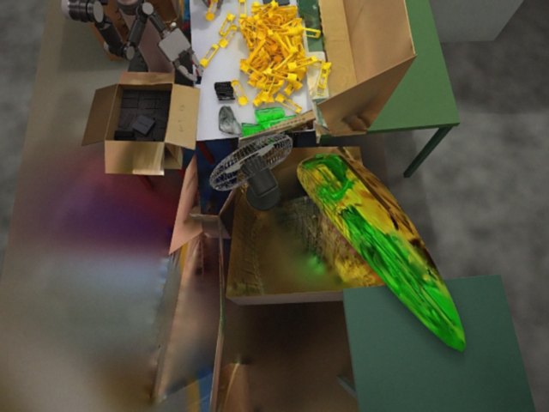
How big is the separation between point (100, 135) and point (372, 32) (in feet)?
4.783

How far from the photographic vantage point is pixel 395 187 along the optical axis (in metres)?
2.812

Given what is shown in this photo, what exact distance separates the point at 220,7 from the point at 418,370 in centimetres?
226.0

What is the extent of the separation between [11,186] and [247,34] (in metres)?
2.044

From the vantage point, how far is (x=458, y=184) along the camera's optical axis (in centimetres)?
281.3

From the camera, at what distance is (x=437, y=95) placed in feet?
6.966

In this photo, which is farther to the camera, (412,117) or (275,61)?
(275,61)

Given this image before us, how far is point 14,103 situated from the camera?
10.042 ft

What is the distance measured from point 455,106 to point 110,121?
1840 millimetres

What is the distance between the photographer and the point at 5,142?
2.962m

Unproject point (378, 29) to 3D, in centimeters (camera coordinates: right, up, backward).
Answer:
(48.1, 81.3, -180.3)

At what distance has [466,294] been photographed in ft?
5.940

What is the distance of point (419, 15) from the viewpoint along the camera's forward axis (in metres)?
2.284

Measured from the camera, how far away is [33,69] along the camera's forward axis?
3.150 meters

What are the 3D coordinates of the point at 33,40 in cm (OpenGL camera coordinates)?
(-199.7, 136.6, -323.5)

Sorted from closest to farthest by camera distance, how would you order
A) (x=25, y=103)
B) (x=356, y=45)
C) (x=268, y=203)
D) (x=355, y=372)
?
(x=355, y=372) → (x=268, y=203) → (x=356, y=45) → (x=25, y=103)

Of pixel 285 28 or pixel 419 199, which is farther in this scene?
pixel 419 199

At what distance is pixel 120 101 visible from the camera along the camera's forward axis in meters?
2.197

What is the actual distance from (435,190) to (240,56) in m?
1.636

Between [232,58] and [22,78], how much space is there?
1.972 m

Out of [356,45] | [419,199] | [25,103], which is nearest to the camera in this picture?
[356,45]

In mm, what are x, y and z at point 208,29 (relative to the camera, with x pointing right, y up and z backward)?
(-398, 1055, -2340)
